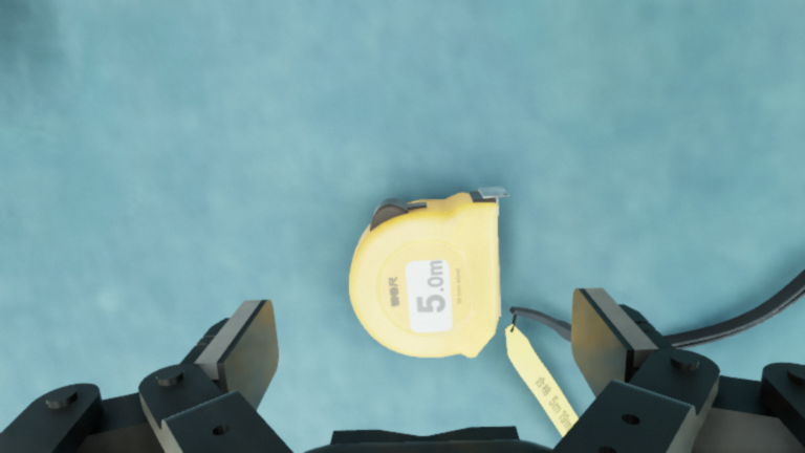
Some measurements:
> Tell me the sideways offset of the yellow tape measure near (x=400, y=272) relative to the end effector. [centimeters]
left by 0.8 cm
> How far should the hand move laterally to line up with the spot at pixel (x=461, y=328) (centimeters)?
right by 1.7 cm
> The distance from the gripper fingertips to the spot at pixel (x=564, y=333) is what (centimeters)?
10.2 cm
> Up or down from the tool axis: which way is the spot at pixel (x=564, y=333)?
down
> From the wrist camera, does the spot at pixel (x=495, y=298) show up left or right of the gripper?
right
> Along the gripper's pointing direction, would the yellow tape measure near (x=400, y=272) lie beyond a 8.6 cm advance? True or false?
false
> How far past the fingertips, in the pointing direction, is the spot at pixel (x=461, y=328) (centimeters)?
4.7 cm
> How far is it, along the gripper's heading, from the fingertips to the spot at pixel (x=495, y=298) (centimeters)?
4.8 cm
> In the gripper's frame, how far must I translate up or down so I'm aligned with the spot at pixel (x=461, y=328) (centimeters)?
down by 2.8 cm
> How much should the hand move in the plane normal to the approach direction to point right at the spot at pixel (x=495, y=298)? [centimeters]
right by 2.9 cm and down by 1.5 cm
